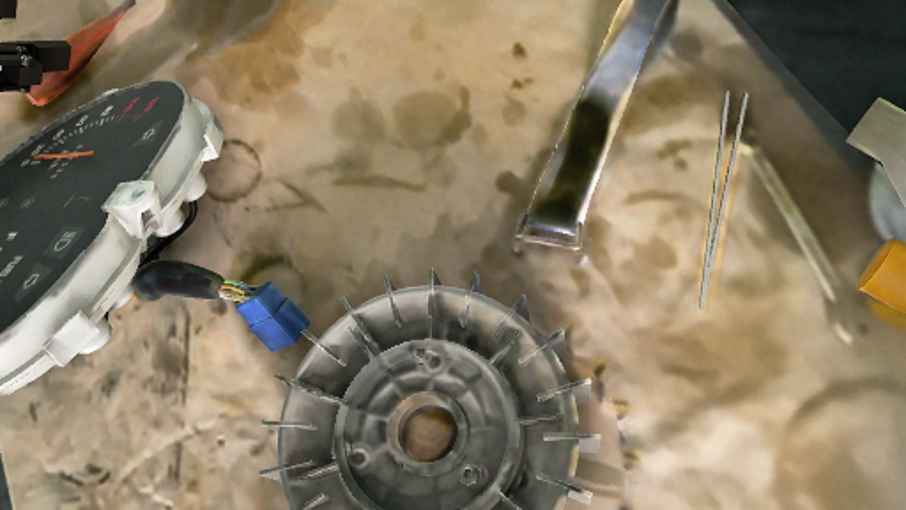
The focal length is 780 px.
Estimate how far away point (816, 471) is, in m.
0.343
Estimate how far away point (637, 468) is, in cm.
35.5
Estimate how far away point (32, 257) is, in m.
0.327
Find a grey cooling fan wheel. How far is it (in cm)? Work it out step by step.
Pixel: (434, 401)
Edge pixels: (288, 388), (590, 388)
Span in the image = 590 − 288 = 302 px
Real span ≈ 13.2 cm
Depth = focal length × real span ÷ span in the image = 780 × 13.2 ÷ 302 = 34.1 cm
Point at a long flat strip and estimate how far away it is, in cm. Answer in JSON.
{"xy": [611, 64], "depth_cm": 42.8}
